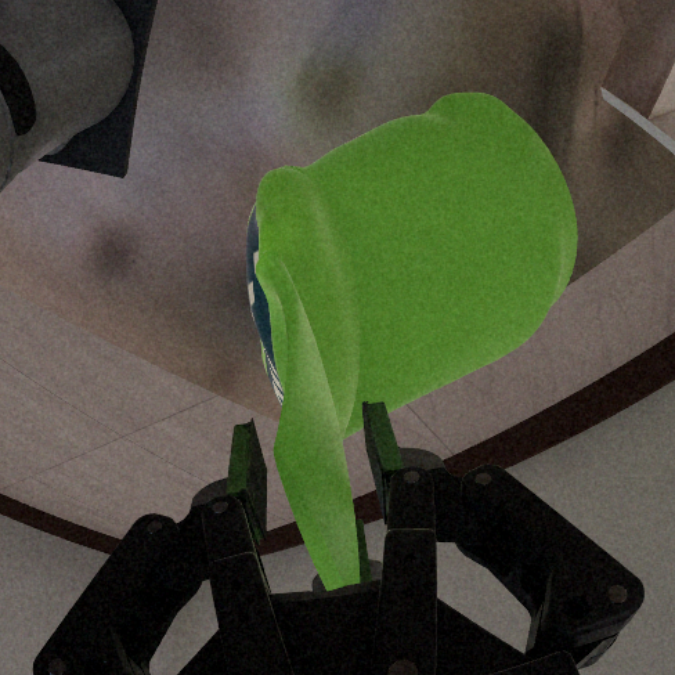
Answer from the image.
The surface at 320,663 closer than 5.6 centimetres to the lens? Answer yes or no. no
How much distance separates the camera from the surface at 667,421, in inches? 25.5 inches
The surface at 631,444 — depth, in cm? 68.7 centimetres
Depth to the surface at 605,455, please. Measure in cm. 72.0 centimetres
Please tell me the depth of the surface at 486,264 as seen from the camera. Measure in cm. 29.0 centimetres
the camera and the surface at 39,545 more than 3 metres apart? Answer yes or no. no
